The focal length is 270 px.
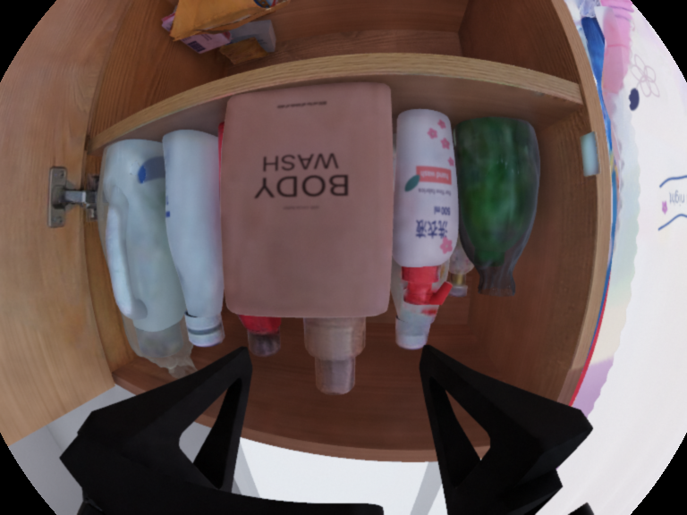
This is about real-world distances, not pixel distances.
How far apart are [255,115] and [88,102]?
0.242 m

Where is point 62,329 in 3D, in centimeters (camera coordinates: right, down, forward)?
(-29.4, 7.5, 15.7)

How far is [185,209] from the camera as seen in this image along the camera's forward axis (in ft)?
0.682

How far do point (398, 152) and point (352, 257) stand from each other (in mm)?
99

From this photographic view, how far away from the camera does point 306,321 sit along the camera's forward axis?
0.180 metres

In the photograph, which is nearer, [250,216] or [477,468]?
[477,468]

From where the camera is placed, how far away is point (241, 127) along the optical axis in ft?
0.487

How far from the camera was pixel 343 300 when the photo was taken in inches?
6.33

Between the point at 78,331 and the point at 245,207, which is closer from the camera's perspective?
the point at 245,207

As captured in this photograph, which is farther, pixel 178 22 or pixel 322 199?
pixel 178 22

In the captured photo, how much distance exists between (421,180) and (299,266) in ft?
0.355

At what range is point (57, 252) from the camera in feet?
0.516

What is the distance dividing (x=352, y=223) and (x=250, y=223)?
63 millimetres

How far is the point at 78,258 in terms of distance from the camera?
0.603ft

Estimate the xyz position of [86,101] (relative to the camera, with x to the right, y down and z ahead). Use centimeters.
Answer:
(-28.5, -17.3, 15.6)

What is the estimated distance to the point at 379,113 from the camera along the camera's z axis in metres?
0.144

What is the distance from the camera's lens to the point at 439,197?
186mm
